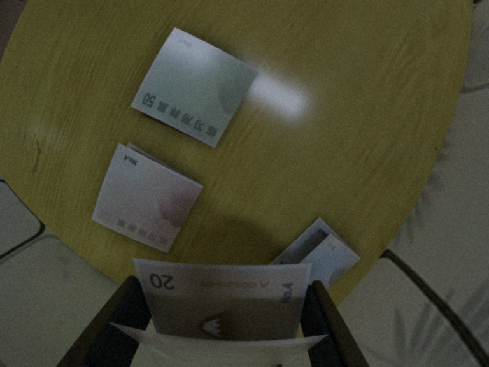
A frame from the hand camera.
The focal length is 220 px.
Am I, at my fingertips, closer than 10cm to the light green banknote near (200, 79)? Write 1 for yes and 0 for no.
0
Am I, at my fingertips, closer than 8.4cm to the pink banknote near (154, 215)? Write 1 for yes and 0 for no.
0
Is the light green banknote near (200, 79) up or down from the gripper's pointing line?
up
